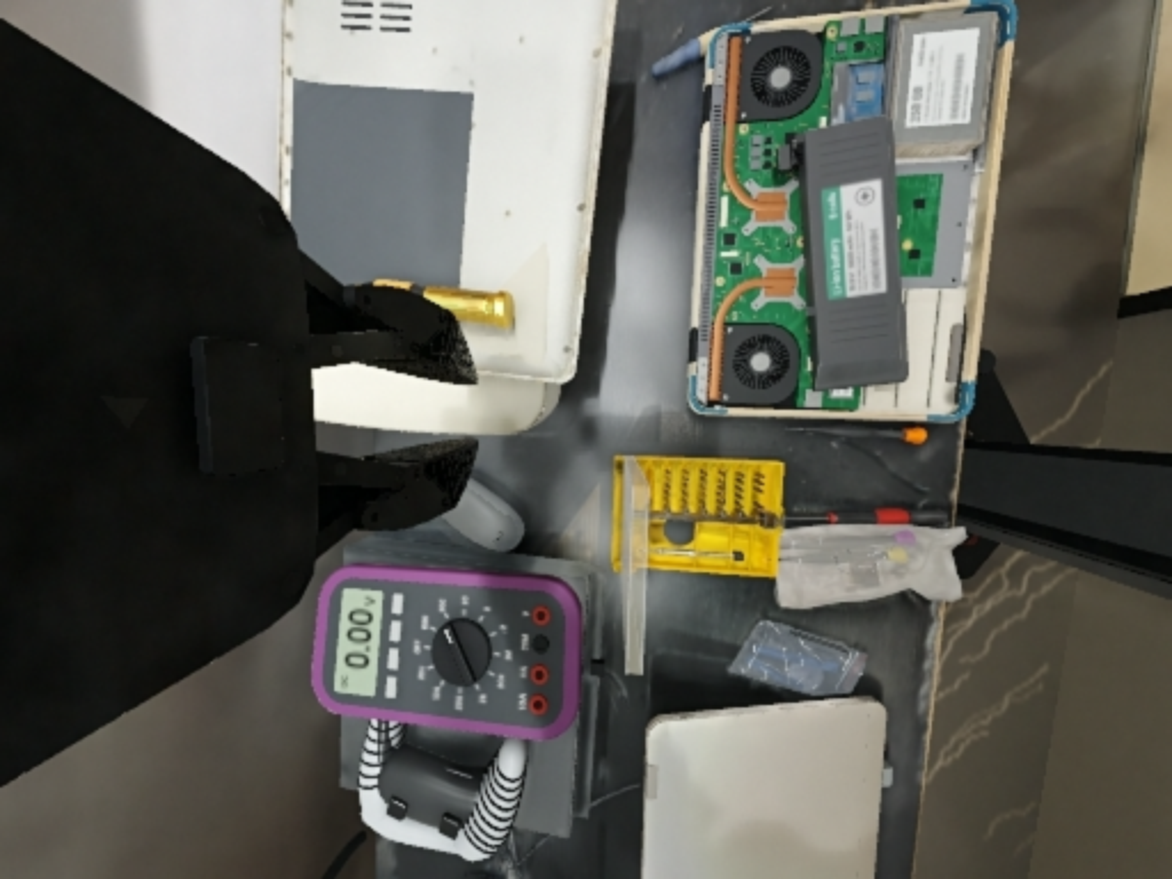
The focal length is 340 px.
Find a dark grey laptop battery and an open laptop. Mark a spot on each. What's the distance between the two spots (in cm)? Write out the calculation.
Dark grey laptop battery: at (838, 271), depth ≈ 27.8 cm
Open laptop: at (756, 351), depth ≈ 30.4 cm
Offset across the image ≈ 8.1 cm
Depth offset = 30.4 - 27.8 = 2.6 cm
Straight-line distance = √(offset across the image² + depth offset²) = √(8.1² + 2.6²) = 8.5 cm
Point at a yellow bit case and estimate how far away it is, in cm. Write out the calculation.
Pixel: (662, 491)
Opposite edges: (613, 564), (778, 569)
Apparent span = √((778 - 613)² + (569 - 564)²) = 165 px
True span ≈ 15.8 cm
Distance from the camera = focal length · true span / apparent span = 340 · 15.8 / 165 = 32.6 cm
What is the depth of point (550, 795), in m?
0.34
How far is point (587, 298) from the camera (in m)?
0.34
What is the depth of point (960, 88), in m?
0.27
